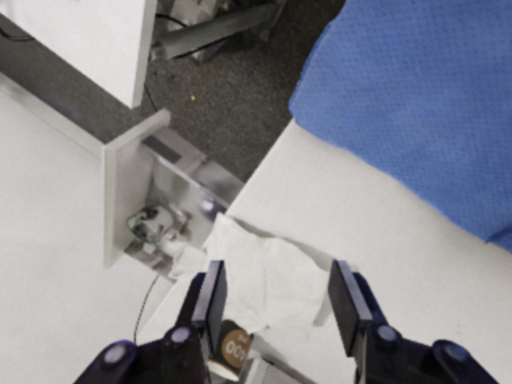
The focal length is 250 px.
- the crumpled white towels at pixel <266, 278> offset from the fingertips along pointing direction: 16.9 cm
- the surface at <206, 262> lateral side vs the fingertips: left
- the surface at <235, 243> distance (gripper tips): 19.8 cm
- Up/down (gripper camera) from the gripper axis to the white paper towel at pixel <230, 305>: down
- lateral correction for the white paper towel at pixel <230, 305>: left
- the crumpled white towels at pixel <266, 278> lateral position vs fingertips: 0.8 cm to the left
